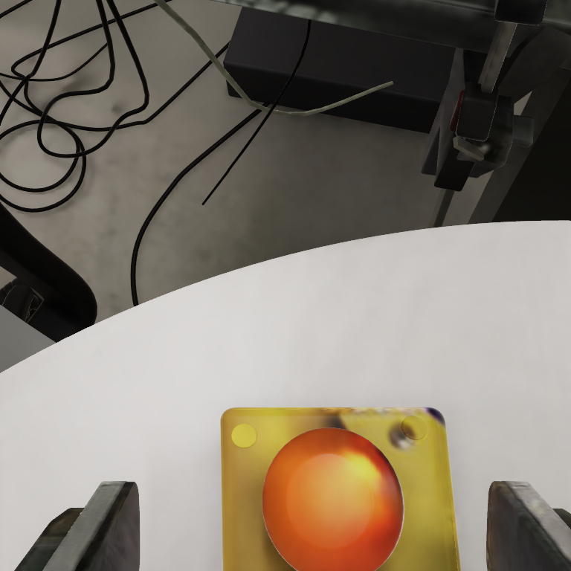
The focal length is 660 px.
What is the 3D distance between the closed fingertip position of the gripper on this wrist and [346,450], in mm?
39

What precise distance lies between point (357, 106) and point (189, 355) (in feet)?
3.152

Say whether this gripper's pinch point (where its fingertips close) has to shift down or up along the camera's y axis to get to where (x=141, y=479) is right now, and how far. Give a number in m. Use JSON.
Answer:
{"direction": "down", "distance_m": 0.030}

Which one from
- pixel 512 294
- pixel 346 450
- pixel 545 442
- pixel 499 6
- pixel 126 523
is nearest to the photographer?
pixel 126 523

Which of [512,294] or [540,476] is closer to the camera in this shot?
[540,476]

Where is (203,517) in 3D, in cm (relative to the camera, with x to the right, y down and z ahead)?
(-3.2, 9.0, 25.5)

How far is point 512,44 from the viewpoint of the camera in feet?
0.926

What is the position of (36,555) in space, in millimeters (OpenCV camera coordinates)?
(-40, 44, 107)

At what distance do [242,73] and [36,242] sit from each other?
686mm

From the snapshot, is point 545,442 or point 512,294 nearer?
point 545,442

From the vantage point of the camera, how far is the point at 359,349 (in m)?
0.278

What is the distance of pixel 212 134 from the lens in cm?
119.8

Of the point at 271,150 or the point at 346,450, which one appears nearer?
the point at 346,450

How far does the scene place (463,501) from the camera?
0.255 meters

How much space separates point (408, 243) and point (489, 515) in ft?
0.588

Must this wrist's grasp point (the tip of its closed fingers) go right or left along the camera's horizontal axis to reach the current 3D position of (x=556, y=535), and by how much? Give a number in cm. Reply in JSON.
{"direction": "right", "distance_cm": 3.8}

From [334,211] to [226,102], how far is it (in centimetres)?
30.2

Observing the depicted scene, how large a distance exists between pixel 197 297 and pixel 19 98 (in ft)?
3.660

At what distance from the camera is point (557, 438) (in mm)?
263

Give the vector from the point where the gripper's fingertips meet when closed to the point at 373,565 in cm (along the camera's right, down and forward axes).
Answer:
(1.7, 2.5, 3.0)

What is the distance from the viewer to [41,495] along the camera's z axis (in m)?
0.260

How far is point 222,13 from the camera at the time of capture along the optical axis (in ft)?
4.272

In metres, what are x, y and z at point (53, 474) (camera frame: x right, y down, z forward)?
(-0.093, 0.075, 0.263)

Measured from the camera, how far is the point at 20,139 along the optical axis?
3.956 feet

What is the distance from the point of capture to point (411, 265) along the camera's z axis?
11.48 inches

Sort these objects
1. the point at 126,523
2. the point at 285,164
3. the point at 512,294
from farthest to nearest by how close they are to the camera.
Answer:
the point at 285,164, the point at 512,294, the point at 126,523

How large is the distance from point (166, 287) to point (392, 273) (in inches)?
32.97
